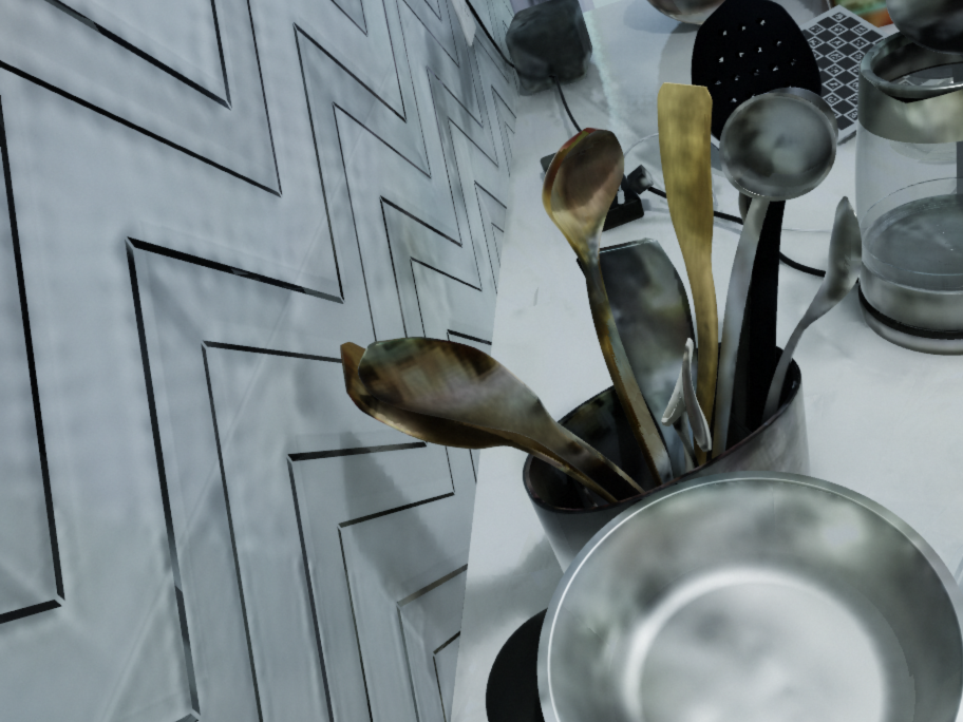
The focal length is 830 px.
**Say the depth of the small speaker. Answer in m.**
1.339 meters

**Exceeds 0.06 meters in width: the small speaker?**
yes

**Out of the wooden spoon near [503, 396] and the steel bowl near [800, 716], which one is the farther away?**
the wooden spoon

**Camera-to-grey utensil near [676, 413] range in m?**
0.546 meters

